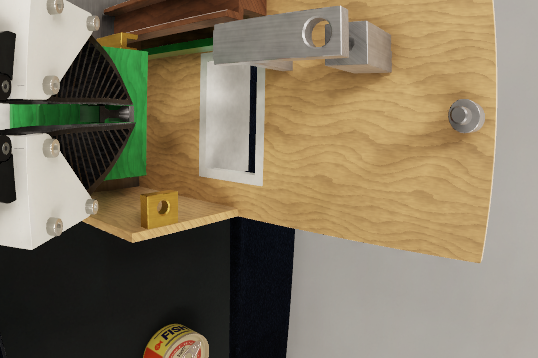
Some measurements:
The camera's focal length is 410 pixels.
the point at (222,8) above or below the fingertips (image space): Above.
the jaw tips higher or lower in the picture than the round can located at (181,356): Higher.
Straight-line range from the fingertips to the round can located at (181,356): 0.295 metres.
